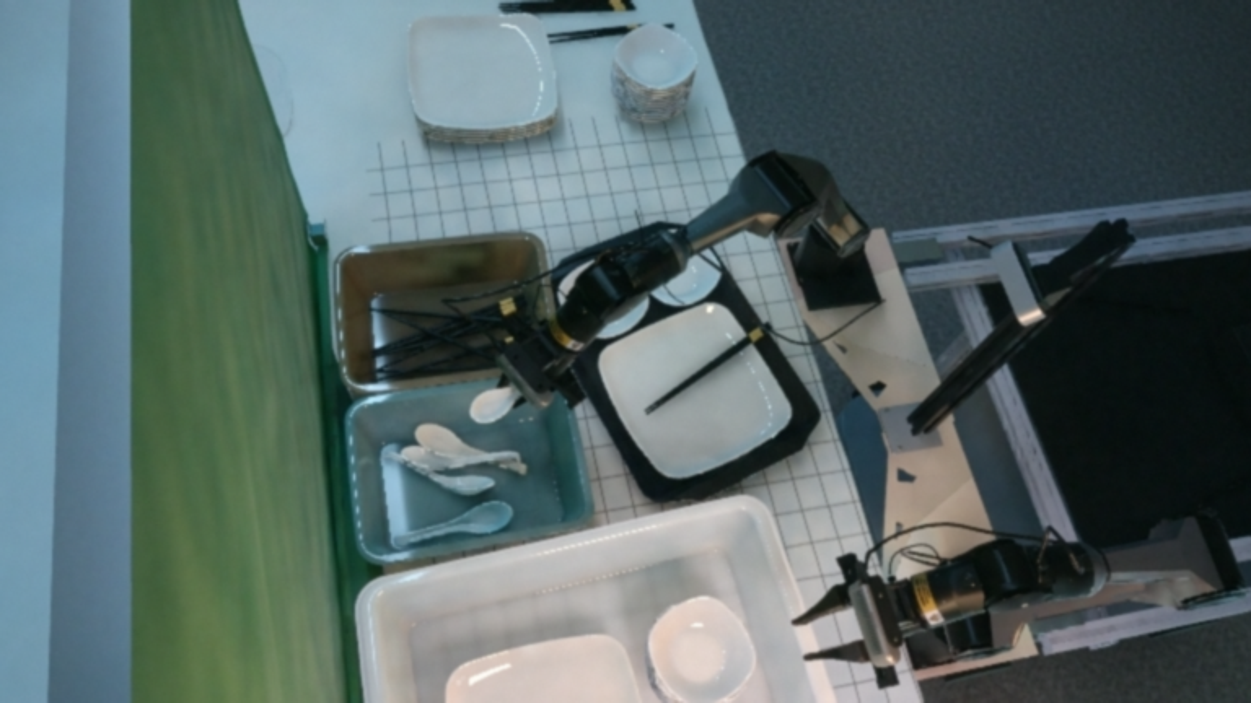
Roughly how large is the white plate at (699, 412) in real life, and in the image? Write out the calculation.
True size ≈ 23.9 cm
Opposite edges: (659, 320), (729, 460)
Apparent size = sqrt((729 - 659)^2 + (460 - 320)^2) = 157 px
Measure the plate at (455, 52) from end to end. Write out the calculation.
True size ≈ 23.9 cm
Opposite edges: (407, 74), (553, 70)
Apparent size = sqrt((553 - 407)^2 + (74 - 70)^2) = 146 px
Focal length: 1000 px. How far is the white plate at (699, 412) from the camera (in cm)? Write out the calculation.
Distance = focal length * true size / apparent size = 1000 * 23.9 / 157 = 152.2 cm
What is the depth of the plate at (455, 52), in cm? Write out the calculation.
Distance = focal length * true size / apparent size = 1000 * 23.9 / 146 = 163.7 cm
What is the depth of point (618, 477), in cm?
142.6
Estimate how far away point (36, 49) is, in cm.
162.5
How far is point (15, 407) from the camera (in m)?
1.362
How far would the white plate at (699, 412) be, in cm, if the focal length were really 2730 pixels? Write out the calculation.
Distance = focal length * true size / apparent size = 2730 * 23.9 / 157 = 415.6 cm
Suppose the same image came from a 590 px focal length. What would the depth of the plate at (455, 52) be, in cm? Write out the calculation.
Distance = focal length * true size / apparent size = 590 * 23.9 / 146 = 96.6 cm
